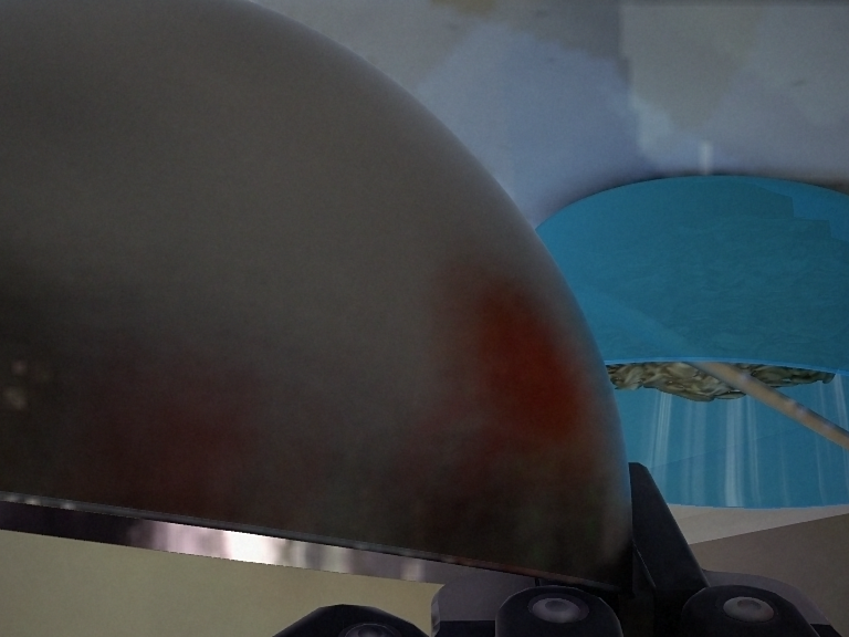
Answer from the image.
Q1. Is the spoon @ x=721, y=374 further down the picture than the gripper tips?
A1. No.

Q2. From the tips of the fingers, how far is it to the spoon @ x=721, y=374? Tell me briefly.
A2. Close to 5.9 inches.

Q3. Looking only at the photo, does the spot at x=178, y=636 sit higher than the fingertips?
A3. No.

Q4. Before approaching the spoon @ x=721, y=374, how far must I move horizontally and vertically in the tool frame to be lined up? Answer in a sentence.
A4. It's 2.2 inches right and 1.0 inches down.

